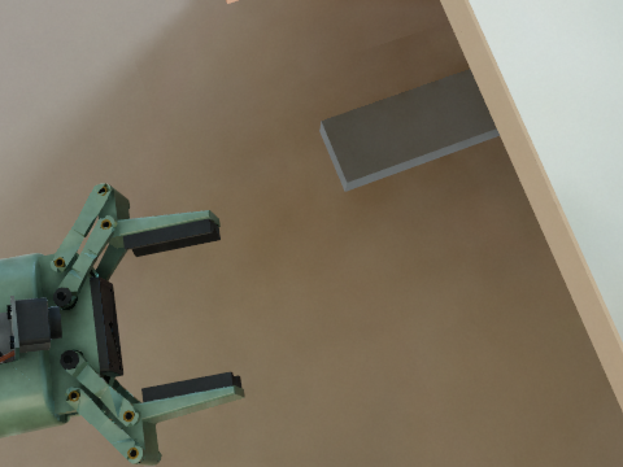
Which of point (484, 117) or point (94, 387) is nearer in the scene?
point (94, 387)

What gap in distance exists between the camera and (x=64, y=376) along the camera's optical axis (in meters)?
0.640

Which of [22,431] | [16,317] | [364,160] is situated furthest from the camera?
[364,160]

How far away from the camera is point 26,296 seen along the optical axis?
0.645 m

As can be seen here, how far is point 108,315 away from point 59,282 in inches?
1.29

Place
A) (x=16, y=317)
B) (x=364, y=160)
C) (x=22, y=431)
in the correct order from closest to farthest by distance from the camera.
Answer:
(x=16, y=317)
(x=22, y=431)
(x=364, y=160)

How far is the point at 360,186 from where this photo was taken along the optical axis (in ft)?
3.960

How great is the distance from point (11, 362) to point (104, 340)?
1.99 inches

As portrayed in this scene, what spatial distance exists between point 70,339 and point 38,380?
0.028m

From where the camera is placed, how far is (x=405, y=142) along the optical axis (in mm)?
1191

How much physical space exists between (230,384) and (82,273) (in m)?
0.103

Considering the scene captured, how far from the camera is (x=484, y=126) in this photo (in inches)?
47.22

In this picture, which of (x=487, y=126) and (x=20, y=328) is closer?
(x=20, y=328)

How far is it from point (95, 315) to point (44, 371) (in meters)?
0.039

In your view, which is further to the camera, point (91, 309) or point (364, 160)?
point (364, 160)

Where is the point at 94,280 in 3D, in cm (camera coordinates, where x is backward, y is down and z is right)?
(-64.9, 2.6, -11.8)

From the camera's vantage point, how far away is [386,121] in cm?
119.6

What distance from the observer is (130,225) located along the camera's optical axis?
0.653m

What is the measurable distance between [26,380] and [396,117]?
0.642 m

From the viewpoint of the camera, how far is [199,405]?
627 millimetres

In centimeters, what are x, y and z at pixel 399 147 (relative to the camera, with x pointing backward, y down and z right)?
(-118.9, -8.7, 8.8)

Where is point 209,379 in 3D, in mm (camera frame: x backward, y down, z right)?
(-627, 77, -54)

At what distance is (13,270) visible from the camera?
25.63 inches
